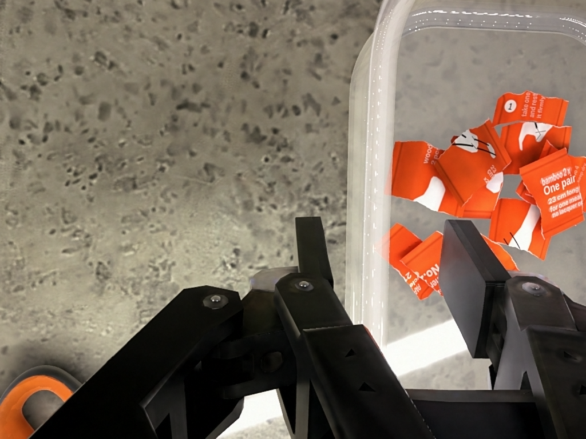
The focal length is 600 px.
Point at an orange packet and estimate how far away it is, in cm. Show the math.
Pixel: (456, 169)
Edge pixels: (454, 140), (490, 180)
Span in pixels = sqrt((490 - 454)**2 + (180 - 140)**2) = 54 px
Actual span ~ 1.8 cm
Distance = focal length * actual span / span in pixels = 600 * 1.8 / 54 = 20.0 cm
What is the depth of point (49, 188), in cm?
19.0
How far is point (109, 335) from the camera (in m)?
0.20
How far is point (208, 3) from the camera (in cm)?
19.2
